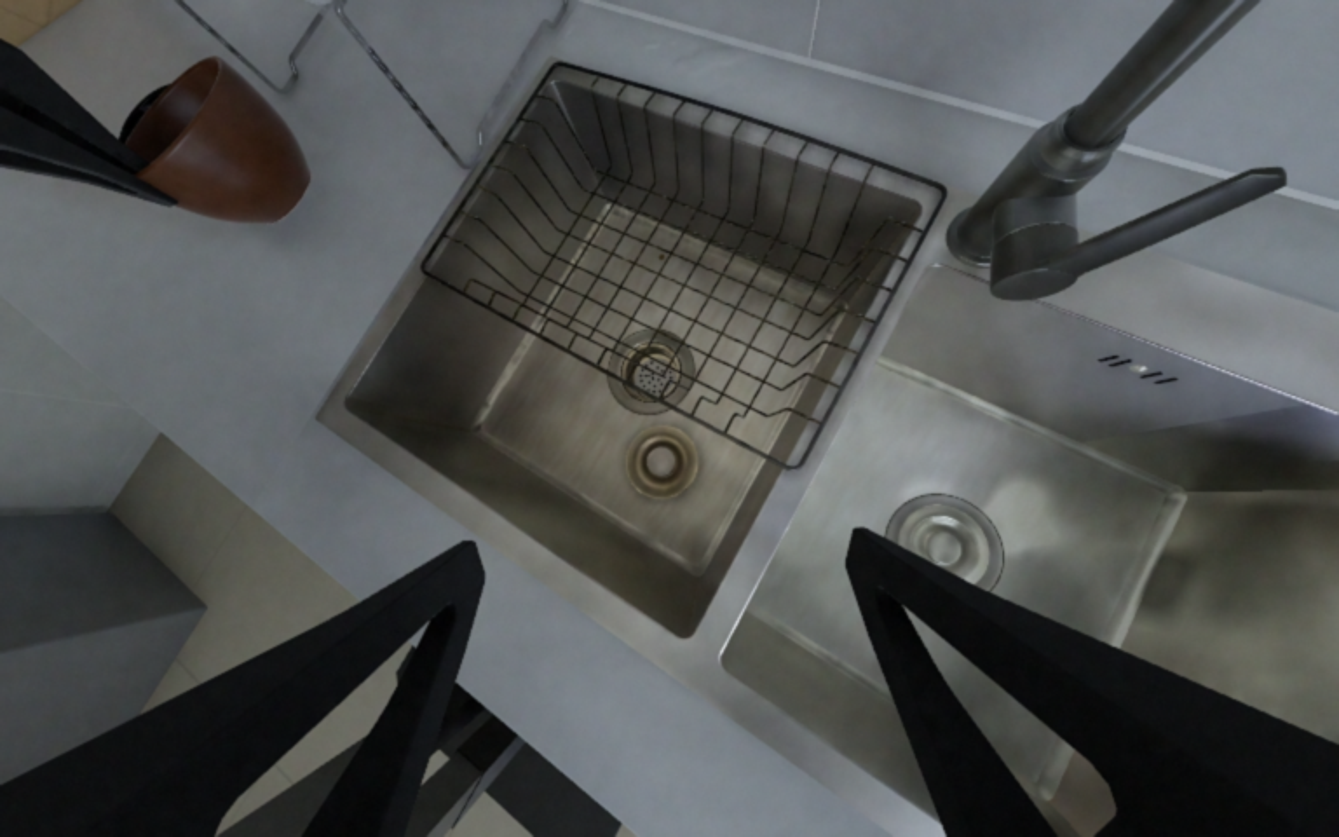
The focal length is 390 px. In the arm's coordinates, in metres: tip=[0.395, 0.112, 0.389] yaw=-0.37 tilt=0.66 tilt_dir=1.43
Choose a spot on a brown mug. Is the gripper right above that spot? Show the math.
Brown mug: at (208, 115)
Going straight down, the gripper lands at: (719, 503)
Gap right in the image: about -0.290 m
Gap up in the image: about 0.253 m
Image right, in the arm's axes = (cos(yaw), sin(yaw)) = (cos(-0.37), sin(-0.37)) = (0.932, -0.362)
Image up, in the arm's axes = (-sin(yaw), cos(yaw)) = (0.362, 0.932)
Move = gap right * image right + gap up * image up = -0.290 * (0.932, -0.362) + 0.253 * (0.362, 0.932) = (-0.179, 0.341) m
Goal = tip + move = (0.395, 0.112) + (-0.179, 0.341) = (0.216, 0.453) m
Length of the move = sqrt((-0.179)^2 + 0.341^2) = 0.385 m
Lined up (within 0.02 m)? 0.385 >= 0.02, so no
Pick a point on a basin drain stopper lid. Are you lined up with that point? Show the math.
Basin drain stopper lid: at (670, 454)
Going straight down, the gripper lands at: (719, 503)
Gap right in the image: about -0.054 m
Gap up in the image: about 0.059 m
Image right, in the arm's axes = (cos(yaw), sin(yaw)) = (cos(-0.37), sin(-0.37)) = (0.932, -0.362)
Image up, in the arm's axes = (-sin(yaw), cos(yaw)) = (0.362, 0.932)
Move = gap right * image right + gap up * image up = -0.054 * (0.932, -0.362) + 0.059 * (0.362, 0.932) = (-0.029, 0.075) m
Goal = tip + move = (0.395, 0.112) + (-0.029, 0.075) = (0.366, 0.187) m
Length of the move = sqrt((-0.029)^2 + 0.075^2) = 0.080 m
Lined up (within 0.02 m)? 0.080 >= 0.02, so no
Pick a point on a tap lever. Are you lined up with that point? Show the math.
Tap lever: at (1057, 250)
Going straight down, the gripper lands at: (719, 503)
Gap right in the image: about 0.207 m
Gap up in the image: about 0.144 m
Image right, in the arm's axes = (cos(yaw), sin(yaw)) = (cos(-0.37), sin(-0.37)) = (0.932, -0.362)
Image up, in the arm's axes = (-sin(yaw), cos(yaw)) = (0.362, 0.932)
Move = gap right * image right + gap up * image up = 0.207 * (0.932, -0.362) + 0.144 * (0.362, 0.932) = (0.245, 0.059) m
Goal = tip + move = (0.395, 0.112) + (0.245, 0.059) = (0.640, 0.171) m
Length of the move = sqrt(0.245^2 + 0.059^2) = 0.252 m
Lined up (within 0.02 m)? 0.252 >= 0.02, so no
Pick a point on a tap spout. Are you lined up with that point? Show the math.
Tap spout: at (1114, 100)
Going straight down, the gripper lands at: (719, 503)
Gap right in the image: about 0.206 m
Gap up in the image: about 0.190 m
Image right, in the arm's axes = (cos(yaw), sin(yaw)) = (cos(-0.37), sin(-0.37)) = (0.932, -0.362)
Image up, in the arm's axes = (-sin(yaw), cos(yaw)) = (0.362, 0.932)
Move = gap right * image right + gap up * image up = 0.206 * (0.932, -0.362) + 0.190 * (0.362, 0.932) = (0.261, 0.103) m
Goal = tip + move = (0.395, 0.112) + (0.261, 0.103) = (0.656, 0.215) m
Length of the move = sqrt(0.261^2 + 0.103^2) = 0.281 m
Lined up (within 0.02 m)? 0.281 >= 0.02, so no
